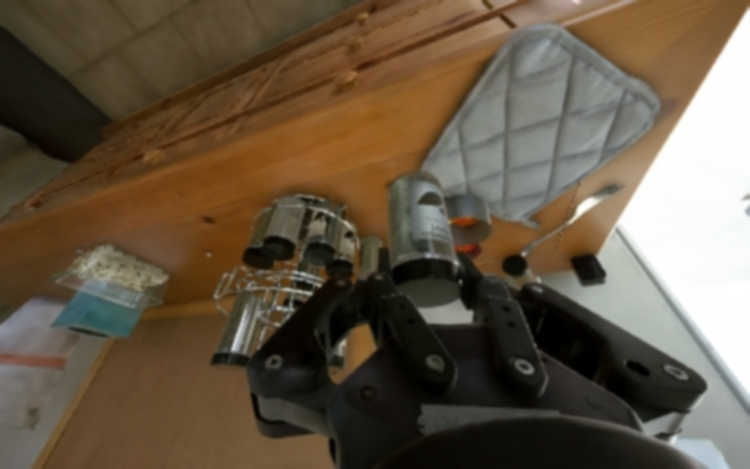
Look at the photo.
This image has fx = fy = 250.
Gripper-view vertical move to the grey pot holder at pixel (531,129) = up
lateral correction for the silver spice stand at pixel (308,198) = left
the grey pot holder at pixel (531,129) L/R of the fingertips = right
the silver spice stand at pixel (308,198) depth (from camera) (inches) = 15
